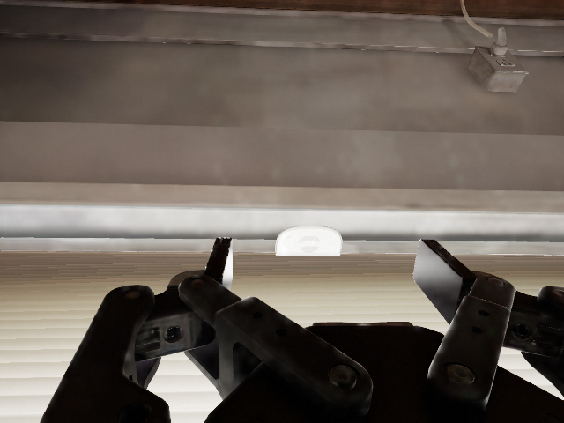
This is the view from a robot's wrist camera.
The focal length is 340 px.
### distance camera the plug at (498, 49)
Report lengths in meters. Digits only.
0.694

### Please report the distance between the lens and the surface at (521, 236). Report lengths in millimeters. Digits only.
313

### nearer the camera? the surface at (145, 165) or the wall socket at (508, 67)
surface at (145, 165)

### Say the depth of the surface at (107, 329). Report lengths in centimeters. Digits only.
8.9

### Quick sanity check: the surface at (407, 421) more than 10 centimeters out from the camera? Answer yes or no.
no

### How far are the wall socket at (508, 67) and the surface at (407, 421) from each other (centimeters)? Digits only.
80.6

